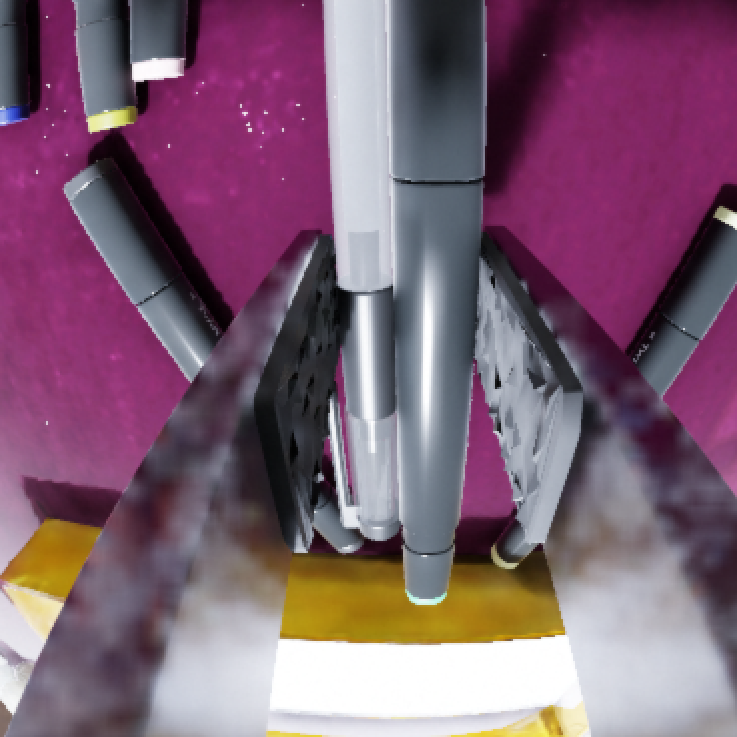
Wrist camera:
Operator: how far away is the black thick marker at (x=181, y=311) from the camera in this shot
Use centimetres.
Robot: Around 11.9 cm
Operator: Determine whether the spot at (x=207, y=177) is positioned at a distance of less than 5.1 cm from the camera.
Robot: No
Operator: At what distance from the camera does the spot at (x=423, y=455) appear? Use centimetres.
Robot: Around 9.4 cm
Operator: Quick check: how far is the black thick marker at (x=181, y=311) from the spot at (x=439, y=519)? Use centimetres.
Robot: Around 8.1 cm
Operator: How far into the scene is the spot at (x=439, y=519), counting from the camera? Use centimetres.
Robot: Around 10.4 cm
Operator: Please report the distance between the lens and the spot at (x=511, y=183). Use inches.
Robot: Around 4.4 in
